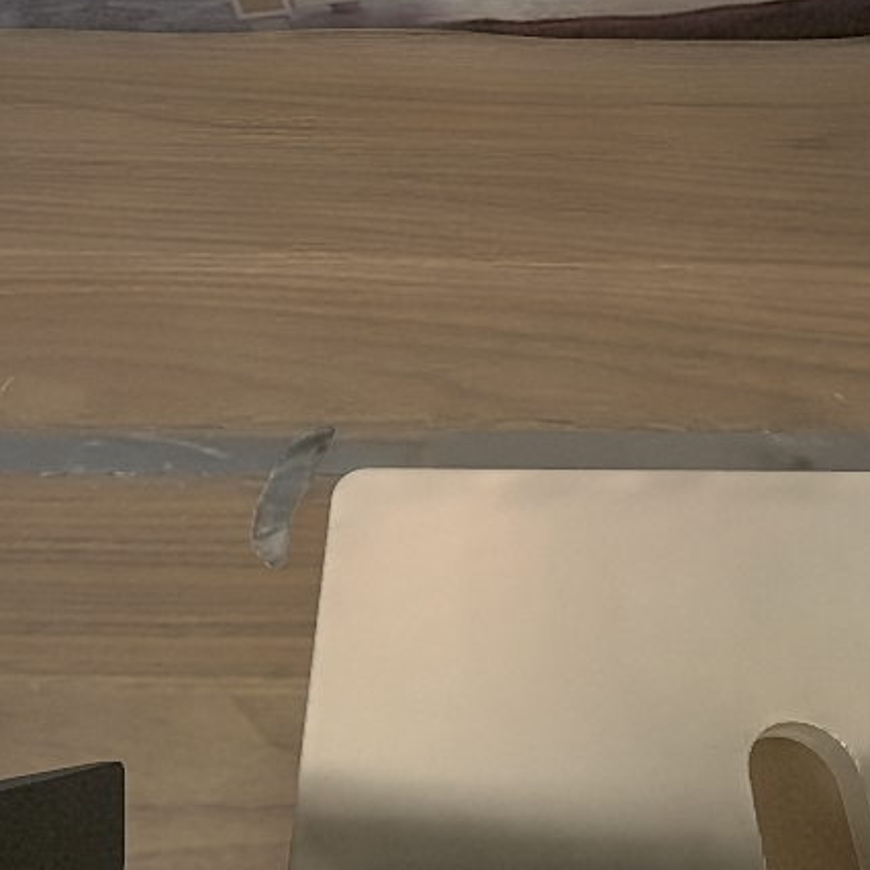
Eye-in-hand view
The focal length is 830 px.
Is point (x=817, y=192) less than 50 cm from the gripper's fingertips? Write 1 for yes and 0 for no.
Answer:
1
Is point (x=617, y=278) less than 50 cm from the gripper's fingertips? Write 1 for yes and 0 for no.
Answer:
1
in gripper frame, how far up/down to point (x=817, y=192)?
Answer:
12.7 cm up
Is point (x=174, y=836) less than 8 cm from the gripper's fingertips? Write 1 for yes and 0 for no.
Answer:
0
